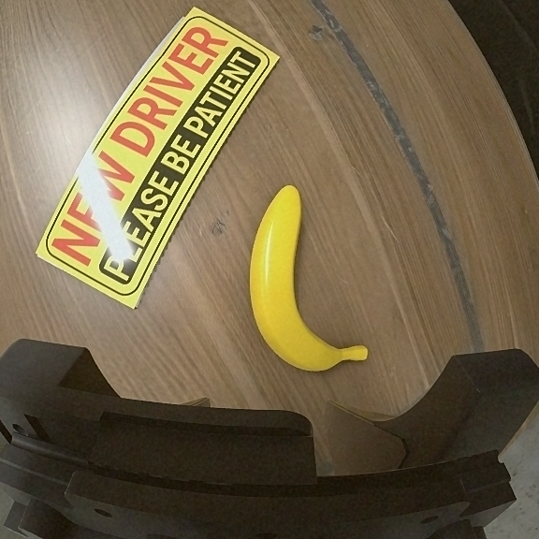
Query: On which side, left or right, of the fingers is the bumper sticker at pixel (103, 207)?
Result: left
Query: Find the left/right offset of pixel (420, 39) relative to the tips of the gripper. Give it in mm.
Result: right 193
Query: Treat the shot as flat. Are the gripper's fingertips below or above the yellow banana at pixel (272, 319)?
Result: Below.
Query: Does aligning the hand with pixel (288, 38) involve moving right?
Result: Yes.
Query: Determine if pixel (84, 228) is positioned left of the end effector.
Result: Yes.
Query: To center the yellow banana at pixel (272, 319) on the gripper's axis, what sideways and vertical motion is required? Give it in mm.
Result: right 2; down 12
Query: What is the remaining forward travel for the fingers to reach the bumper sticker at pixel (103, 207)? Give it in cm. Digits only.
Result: 12.9
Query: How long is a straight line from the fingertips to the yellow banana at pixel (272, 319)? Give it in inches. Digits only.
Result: 3.8
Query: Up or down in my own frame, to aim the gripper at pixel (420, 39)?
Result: up
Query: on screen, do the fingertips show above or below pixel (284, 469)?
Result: Above.
